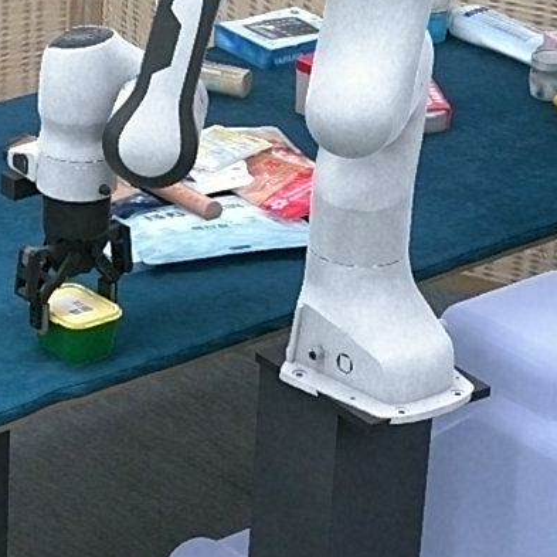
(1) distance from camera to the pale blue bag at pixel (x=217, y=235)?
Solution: 3.57 m
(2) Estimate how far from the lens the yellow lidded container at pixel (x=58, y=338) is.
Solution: 3.28 m
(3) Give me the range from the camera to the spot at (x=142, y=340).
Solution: 3.35 m
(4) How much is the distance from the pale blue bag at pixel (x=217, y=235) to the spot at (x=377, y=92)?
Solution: 0.55 m
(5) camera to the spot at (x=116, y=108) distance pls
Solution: 3.10 m
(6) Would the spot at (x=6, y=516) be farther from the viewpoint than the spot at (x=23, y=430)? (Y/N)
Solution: N
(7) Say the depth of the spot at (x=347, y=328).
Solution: 3.22 m
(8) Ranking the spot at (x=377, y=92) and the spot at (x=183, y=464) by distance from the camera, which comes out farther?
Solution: the spot at (x=183, y=464)
